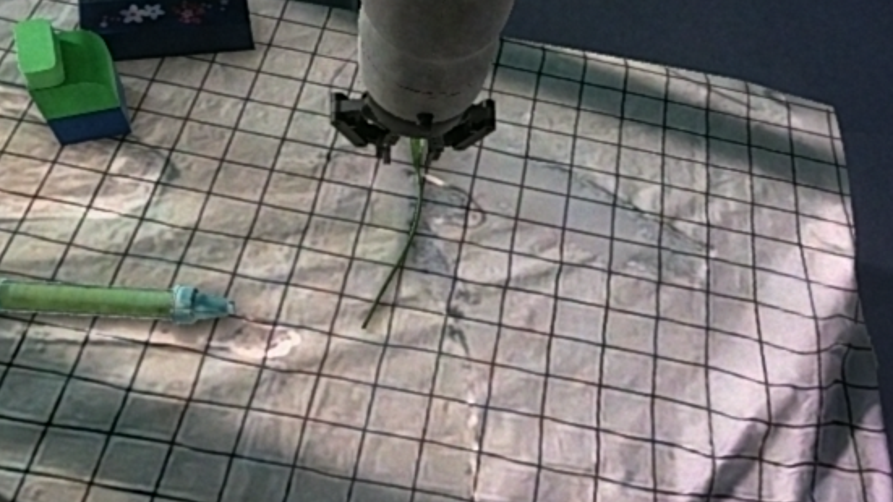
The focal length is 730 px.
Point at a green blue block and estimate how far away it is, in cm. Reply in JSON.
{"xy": [80, 68], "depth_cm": 62.3}
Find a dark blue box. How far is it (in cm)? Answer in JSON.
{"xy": [213, 25], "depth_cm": 71.6}
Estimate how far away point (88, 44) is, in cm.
64.0
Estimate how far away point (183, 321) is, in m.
0.593
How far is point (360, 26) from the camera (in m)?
0.443
